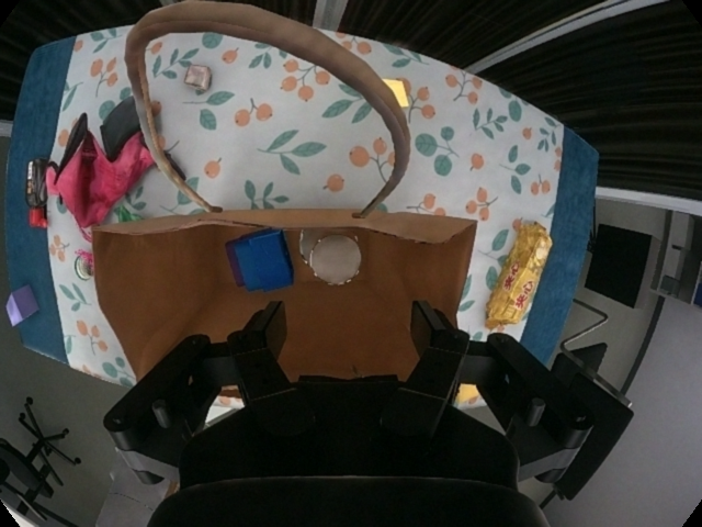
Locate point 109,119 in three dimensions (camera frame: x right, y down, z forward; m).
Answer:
(-0.319, -0.190, 0.256)

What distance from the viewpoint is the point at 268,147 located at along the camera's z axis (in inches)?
13.49

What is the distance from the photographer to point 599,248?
1374 millimetres

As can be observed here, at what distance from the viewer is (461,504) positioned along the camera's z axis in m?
0.02

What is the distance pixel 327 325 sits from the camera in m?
0.28

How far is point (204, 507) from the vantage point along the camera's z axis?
0.072 ft

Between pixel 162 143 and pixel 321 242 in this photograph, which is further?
pixel 162 143

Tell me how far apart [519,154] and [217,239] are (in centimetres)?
48.3

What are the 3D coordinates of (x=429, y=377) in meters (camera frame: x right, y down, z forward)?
(0.022, 0.031, 0.074)

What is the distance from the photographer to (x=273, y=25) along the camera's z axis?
1.9 cm

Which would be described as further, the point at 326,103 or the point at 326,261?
the point at 326,103

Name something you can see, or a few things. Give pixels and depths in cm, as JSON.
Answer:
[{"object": "blue toy block", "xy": [268, 257], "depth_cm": 31.0}, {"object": "purple block", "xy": [25, 305], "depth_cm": 27.9}, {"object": "small shiny block", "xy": [201, 73], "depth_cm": 28.6}, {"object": "gold snack package", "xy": [514, 273], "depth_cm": 41.6}]

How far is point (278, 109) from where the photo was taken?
33.2 centimetres

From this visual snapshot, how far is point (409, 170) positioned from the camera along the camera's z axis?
382mm

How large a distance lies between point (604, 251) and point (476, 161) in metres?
1.68

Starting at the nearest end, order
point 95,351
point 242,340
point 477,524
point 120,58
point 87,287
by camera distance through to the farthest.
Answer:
point 477,524
point 242,340
point 120,58
point 87,287
point 95,351

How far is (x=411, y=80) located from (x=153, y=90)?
36.6 cm

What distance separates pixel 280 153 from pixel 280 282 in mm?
165
